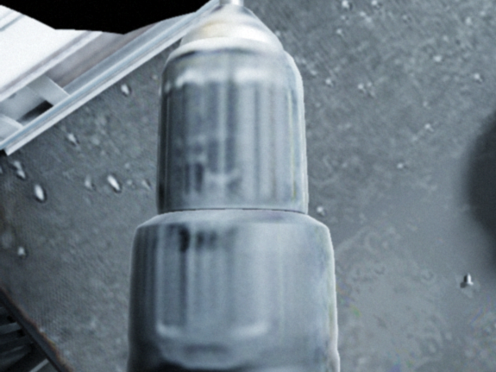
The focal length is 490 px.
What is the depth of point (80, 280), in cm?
31.0
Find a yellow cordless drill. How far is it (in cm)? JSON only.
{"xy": [252, 319], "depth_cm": 9.7}
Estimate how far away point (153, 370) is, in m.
0.101
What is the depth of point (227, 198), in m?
0.103
